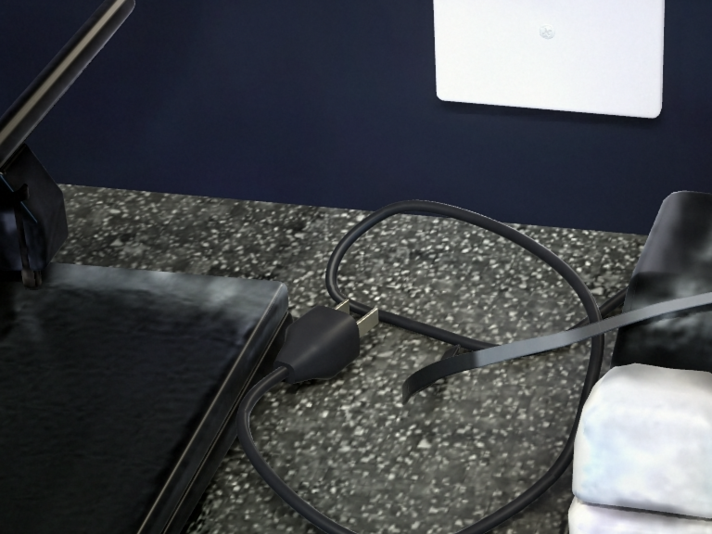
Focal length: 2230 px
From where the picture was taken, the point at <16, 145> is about 0.670 metres away.
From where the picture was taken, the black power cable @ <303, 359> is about 0.768 metres away.
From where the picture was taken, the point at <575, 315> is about 0.809 metres away.
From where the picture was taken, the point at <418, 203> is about 0.811 metres away.
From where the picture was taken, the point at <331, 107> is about 0.865 metres away.
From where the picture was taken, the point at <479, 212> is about 0.871 metres away.
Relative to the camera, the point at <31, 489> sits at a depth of 0.704 metres.
